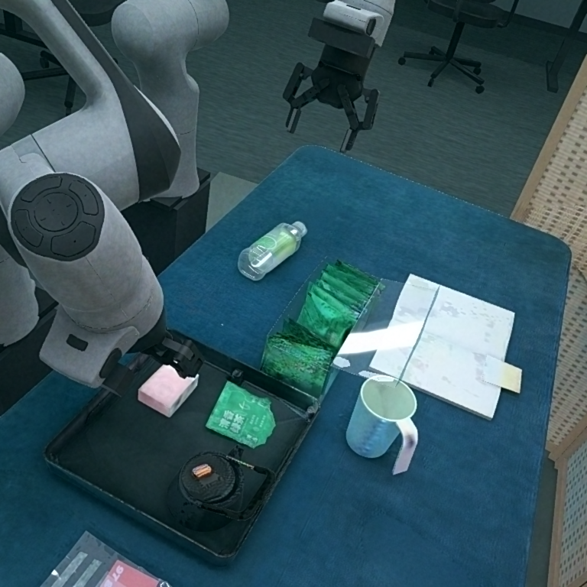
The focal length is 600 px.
Q1. Figure out whether the clear bottle near (251, 267) or the green tea sachet near (243, 423) is nearer the camera.
A1. the green tea sachet

Q2. Not the length, the width: how wide is the clear bottle near (251, 267), in centimetres? Roughly is fine. Spell it out.
A2. six centimetres

Q3. Does the green tea sachet near (243, 423) measure wider than 20 centimetres across? True or false?
A3. false

